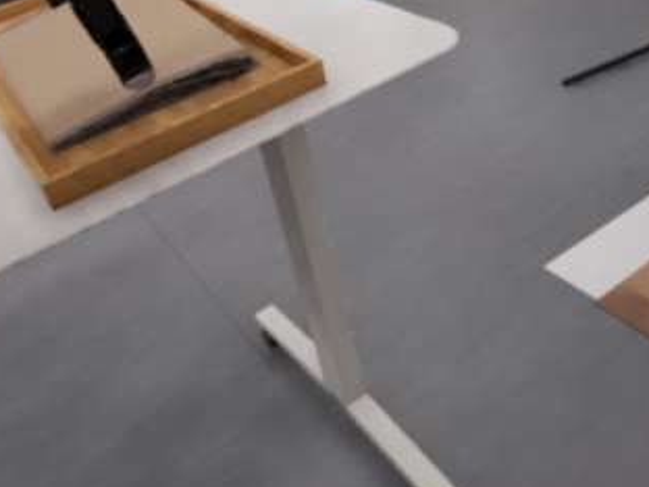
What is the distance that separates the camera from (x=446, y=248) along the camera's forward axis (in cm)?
169.2

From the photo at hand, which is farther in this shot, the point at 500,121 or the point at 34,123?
the point at 500,121

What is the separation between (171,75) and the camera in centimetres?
68.8

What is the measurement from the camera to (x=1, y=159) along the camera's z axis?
69.1cm

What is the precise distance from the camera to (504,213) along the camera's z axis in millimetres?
1746

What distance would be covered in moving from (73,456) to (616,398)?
975 mm

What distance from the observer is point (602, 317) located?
144.9cm

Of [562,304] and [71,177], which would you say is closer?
[71,177]

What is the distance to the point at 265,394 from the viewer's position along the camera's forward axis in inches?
58.04

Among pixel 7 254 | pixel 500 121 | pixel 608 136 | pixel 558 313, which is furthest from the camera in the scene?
pixel 500 121

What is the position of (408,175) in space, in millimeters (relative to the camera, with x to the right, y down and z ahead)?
(215, -173, 1941)

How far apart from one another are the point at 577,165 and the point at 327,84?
129.6 cm

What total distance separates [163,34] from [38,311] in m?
1.216

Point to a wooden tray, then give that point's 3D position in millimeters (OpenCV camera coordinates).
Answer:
[200,117], at (-103, -105, 634)

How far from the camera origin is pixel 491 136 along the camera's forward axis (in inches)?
78.98

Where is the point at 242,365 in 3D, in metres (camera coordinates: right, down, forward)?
(-0.163, 0.240, 1.545)

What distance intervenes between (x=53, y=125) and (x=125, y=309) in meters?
1.120

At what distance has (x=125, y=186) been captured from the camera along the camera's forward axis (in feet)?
2.014
